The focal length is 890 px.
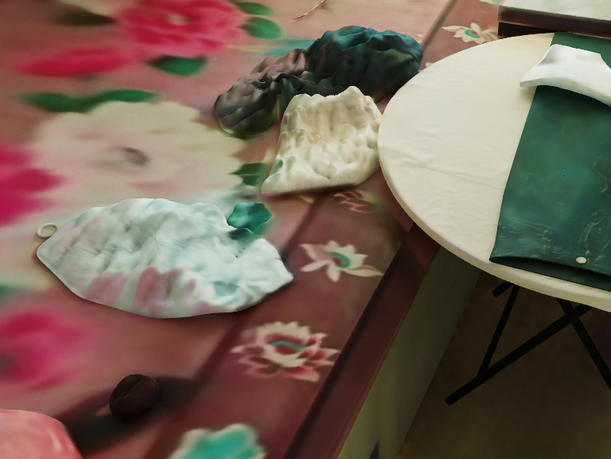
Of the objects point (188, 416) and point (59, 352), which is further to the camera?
point (59, 352)

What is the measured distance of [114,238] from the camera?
176.5cm

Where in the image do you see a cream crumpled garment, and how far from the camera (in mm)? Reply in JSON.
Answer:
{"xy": [342, 154], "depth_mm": 1939}

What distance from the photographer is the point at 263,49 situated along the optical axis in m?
2.406

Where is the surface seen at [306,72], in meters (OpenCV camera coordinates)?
(0.003, -0.385, 2.175)

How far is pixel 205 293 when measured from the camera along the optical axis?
159.8 centimetres

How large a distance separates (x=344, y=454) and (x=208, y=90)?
1008 mm

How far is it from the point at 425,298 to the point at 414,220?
37.2 centimetres

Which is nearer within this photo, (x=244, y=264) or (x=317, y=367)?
(x=317, y=367)

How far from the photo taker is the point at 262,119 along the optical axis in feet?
6.825

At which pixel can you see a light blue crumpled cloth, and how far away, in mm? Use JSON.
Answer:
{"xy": [157, 256], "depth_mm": 1688}

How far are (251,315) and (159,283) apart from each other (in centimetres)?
18.6

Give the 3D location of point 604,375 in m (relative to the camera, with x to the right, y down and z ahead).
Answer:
(0.679, 0.332, 2.016)

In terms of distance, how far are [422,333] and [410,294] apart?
449 mm

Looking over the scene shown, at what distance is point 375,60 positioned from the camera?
84.14 inches

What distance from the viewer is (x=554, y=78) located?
198.4 centimetres

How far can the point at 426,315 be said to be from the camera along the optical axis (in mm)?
2106

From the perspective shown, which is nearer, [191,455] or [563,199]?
[191,455]

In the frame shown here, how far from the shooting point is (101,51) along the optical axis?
2478 millimetres
